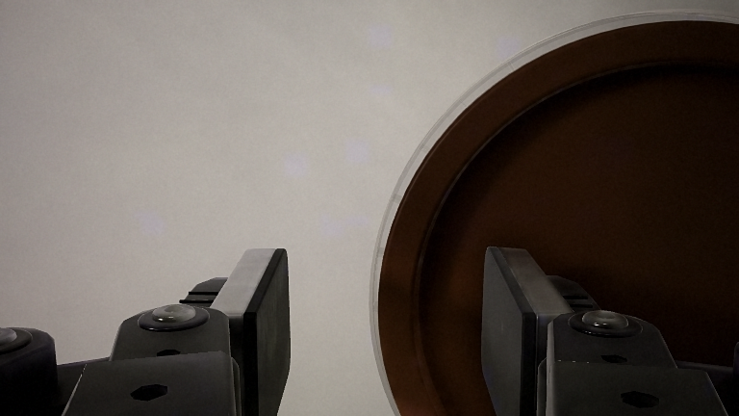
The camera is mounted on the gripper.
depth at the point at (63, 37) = 277 millimetres
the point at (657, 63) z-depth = 130 millimetres
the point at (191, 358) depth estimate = 64 millimetres
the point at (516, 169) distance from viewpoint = 139 millimetres
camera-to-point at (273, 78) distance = 271 millimetres
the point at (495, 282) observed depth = 120 millimetres
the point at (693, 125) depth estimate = 135 millimetres
